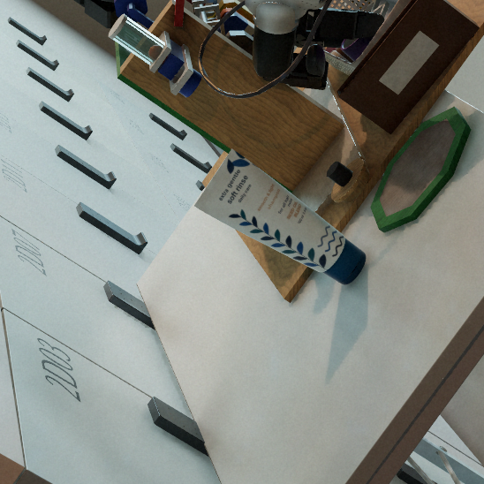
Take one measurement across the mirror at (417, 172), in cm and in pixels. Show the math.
Real span ≈ 12.2 cm
Endpoints: (376, 222), (464, 117)
Apparent span = √((464 - 376)² + (222 - 117)²) = 137 px
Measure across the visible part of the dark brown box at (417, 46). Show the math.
Real span ≈ 13.1 cm
Endpoints: (363, 114), (452, 4)
Apparent span = √((452 - 363)² + (114 - 4)²) = 141 px
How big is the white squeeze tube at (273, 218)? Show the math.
Real span ≈ 15.6 cm
Endpoints: (212, 177), (358, 274)
Apparent span = √((358 - 212)² + (274 - 177)²) = 175 px
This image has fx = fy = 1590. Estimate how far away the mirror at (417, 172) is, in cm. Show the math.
Depth = focal length · real span / apparent span = 1590 · 12.2 / 137 = 141.6 cm
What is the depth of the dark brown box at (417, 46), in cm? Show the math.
Depth = focal length · real span / apparent span = 1590 · 13.1 / 141 = 147.7 cm
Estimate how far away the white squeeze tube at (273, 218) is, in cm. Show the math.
Depth = focal length · real span / apparent span = 1590 · 15.6 / 175 = 141.7 cm
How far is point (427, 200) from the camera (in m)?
1.364
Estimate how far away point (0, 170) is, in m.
2.122
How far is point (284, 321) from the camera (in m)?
1.495
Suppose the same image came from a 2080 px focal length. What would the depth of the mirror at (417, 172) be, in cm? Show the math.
Depth = focal length · real span / apparent span = 2080 · 12.2 / 137 = 185.2 cm
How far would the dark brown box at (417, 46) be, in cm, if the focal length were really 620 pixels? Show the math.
Depth = focal length · real span / apparent span = 620 · 13.1 / 141 = 57.6 cm
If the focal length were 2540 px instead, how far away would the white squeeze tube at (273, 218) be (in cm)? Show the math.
Depth = focal length · real span / apparent span = 2540 · 15.6 / 175 = 226.4 cm
